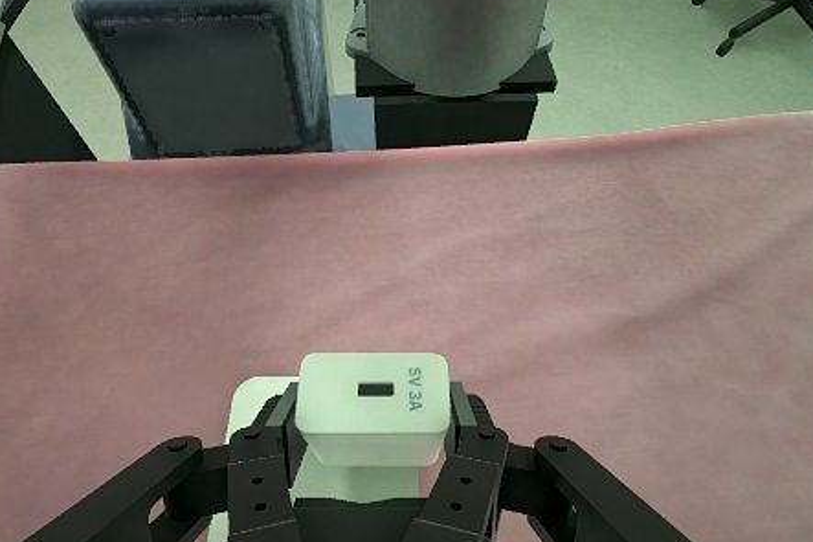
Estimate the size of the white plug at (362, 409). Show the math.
Real span ~ 5.0 cm
Edges: (295, 409), (449, 409)
Span in the image = 449 - 295 = 154 px
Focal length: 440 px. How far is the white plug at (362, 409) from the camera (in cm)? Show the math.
Depth = focal length * real span / span in the image = 440 * 5.0 / 154 = 14.3 cm
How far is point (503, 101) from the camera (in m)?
0.375
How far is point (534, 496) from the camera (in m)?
0.119
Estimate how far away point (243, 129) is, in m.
0.520
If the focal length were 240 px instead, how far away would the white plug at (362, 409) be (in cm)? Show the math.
Depth = focal length * real span / span in the image = 240 * 5.0 / 154 = 7.8 cm
